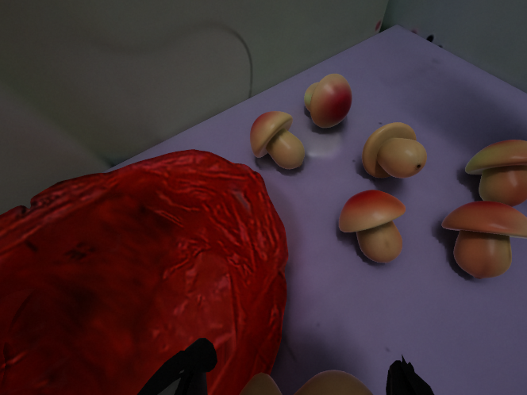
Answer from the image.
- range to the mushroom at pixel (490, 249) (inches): 7.1
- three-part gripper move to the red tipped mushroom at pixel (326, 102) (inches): right 1.7, up 7.8 and forward 6.9
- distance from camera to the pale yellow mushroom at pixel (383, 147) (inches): 8.7
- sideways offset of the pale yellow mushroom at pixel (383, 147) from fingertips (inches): right 4.1
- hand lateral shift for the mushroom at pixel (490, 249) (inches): right 7.2
